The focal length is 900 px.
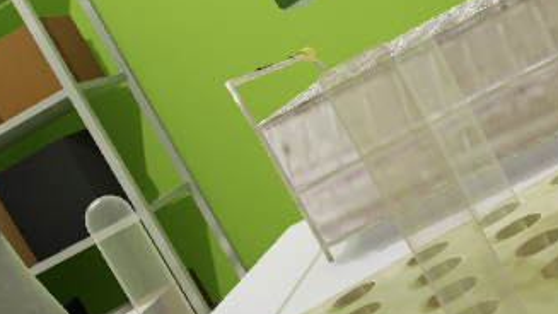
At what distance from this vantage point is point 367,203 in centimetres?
40.9

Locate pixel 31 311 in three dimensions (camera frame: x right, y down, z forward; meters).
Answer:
(-0.137, 0.087, 0.534)

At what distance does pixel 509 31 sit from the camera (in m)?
0.377

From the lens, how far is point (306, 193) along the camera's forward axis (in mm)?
417

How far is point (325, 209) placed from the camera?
1.363ft

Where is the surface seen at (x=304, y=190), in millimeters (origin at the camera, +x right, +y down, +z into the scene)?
(12, 15, 414)

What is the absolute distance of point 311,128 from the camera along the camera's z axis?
410mm

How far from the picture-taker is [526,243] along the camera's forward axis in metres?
0.187

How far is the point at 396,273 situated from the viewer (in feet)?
0.730

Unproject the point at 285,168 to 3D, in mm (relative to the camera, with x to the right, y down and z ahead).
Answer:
(4, 5, 417)

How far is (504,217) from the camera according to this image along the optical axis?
217 millimetres

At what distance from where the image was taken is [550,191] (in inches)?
8.53
